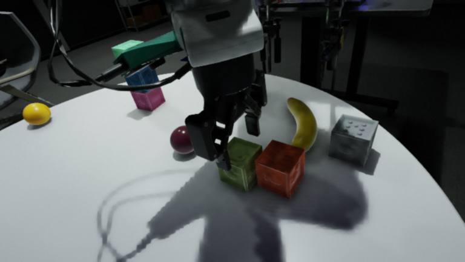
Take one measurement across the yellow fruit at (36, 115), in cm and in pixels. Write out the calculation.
Physical span ≈ 5.7 cm
Opposite edges: (36, 103), (36, 124)
Apparent span = 124 - 103 = 21 px
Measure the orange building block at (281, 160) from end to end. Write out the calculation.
Physical span ≈ 7.5 cm
Opposite edges: (269, 190), (289, 144)
Apparent span = sqrt((289 - 269)^2 + (190 - 144)^2) = 50 px
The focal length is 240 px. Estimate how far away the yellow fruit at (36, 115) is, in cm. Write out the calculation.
Distance = focal length * physical span / apparent span = 240 * 5.7 / 21 = 65.1 cm
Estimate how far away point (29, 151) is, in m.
0.541
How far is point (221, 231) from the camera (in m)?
0.316
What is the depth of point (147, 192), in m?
0.390
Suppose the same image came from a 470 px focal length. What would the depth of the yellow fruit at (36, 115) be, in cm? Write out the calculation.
Distance = focal length * physical span / apparent span = 470 * 5.7 / 21 = 127.6 cm
